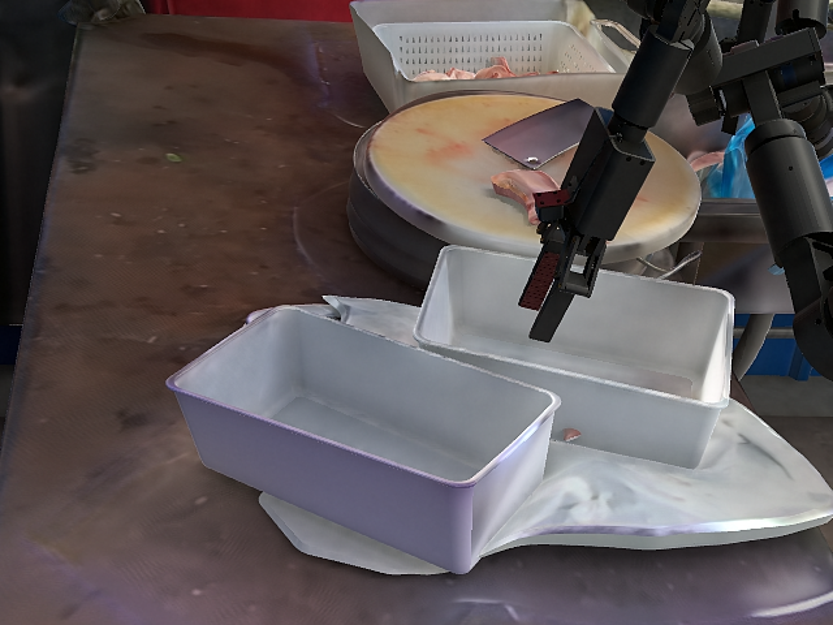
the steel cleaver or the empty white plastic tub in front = The empty white plastic tub
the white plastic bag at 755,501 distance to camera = 5ft
